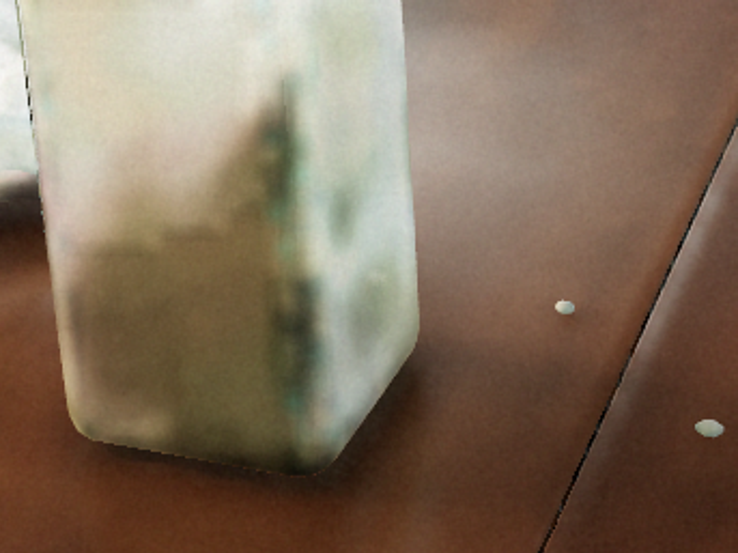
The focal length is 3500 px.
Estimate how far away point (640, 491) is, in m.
0.483
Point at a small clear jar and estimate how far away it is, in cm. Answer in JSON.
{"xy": [274, 156], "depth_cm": 46.3}
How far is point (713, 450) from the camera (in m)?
0.490
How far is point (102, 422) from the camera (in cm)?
50.0
